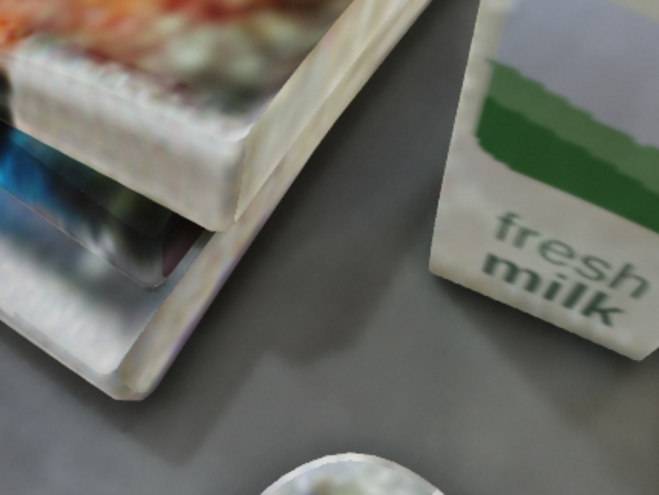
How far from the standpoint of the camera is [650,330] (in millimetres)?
125

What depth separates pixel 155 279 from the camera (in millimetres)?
126

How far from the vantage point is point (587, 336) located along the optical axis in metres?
0.141

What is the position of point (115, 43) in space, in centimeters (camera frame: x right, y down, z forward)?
(-4.1, -4.1, 12.6)

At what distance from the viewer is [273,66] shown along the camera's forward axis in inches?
4.75

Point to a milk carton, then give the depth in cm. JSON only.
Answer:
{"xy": [627, 187], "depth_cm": 9.4}

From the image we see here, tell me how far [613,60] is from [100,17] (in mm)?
100

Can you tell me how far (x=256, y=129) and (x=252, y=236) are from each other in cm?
4.3

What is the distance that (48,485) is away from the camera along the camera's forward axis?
0.138 meters

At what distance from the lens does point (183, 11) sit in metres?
0.128

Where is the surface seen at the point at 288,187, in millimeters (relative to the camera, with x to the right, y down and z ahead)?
(-10, -14, 162)

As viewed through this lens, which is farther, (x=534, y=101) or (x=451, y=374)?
(x=451, y=374)

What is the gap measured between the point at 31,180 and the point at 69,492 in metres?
0.069

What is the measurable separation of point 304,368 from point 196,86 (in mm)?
64

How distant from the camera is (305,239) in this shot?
0.159 meters

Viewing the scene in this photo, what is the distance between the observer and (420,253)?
155 millimetres
